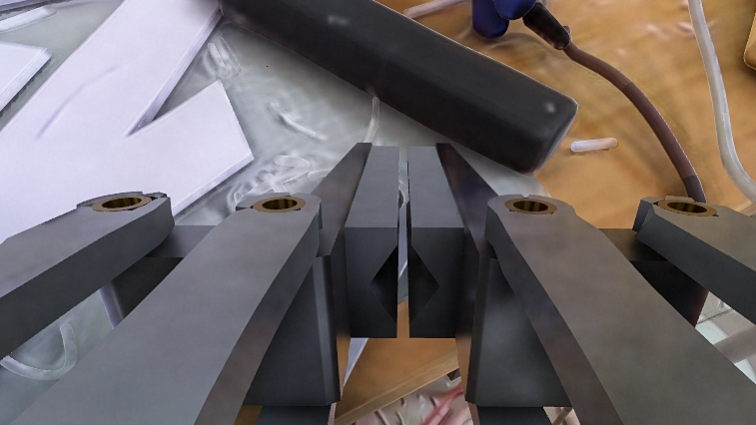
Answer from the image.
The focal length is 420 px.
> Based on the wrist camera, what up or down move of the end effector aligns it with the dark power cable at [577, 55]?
up 3.2 centimetres
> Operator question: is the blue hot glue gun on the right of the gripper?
yes
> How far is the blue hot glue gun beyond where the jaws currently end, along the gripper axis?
6.6 centimetres
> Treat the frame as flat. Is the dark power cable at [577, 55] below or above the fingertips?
above
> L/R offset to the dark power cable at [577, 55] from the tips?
right 6.3 centimetres
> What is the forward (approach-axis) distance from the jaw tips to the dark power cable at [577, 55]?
5.6 centimetres
